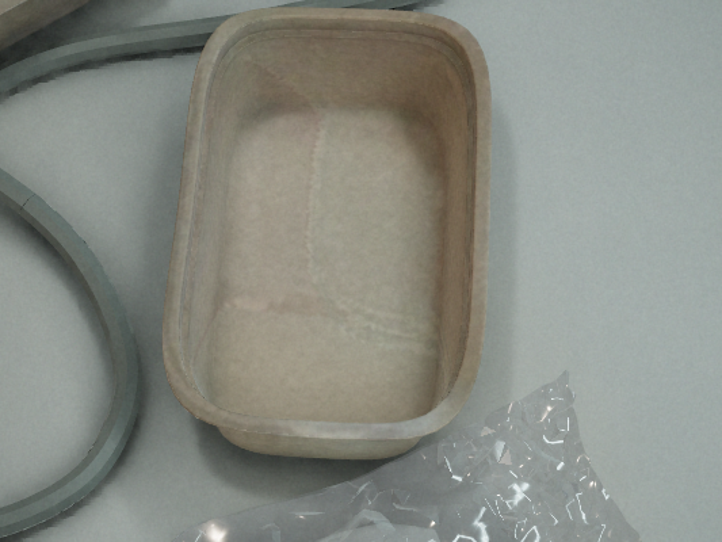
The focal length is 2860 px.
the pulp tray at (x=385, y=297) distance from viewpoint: 1044 mm
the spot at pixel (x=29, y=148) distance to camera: 1082 mm
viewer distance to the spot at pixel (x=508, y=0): 1124 mm
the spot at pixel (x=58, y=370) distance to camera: 1027 mm
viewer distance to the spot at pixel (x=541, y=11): 1122 mm
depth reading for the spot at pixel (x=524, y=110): 1095 mm
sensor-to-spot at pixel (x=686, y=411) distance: 1021 mm
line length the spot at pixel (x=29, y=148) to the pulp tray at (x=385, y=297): 150 mm
